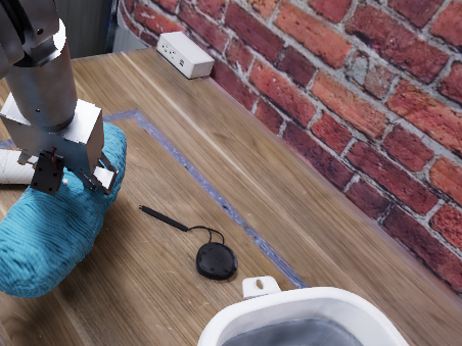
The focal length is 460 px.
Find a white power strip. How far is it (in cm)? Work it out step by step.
Location: (187, 54)
Edge pixels: (160, 34), (207, 75)
Apparent span = sqrt((207 - 160)^2 + (75 - 34)^2) = 62 px
Physical span ≈ 15.6 cm
Depth = focal length * physical span / apparent span = 460 * 15.6 / 62 = 115.7 cm
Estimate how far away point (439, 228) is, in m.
0.85
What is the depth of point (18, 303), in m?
0.63
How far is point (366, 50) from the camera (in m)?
0.84
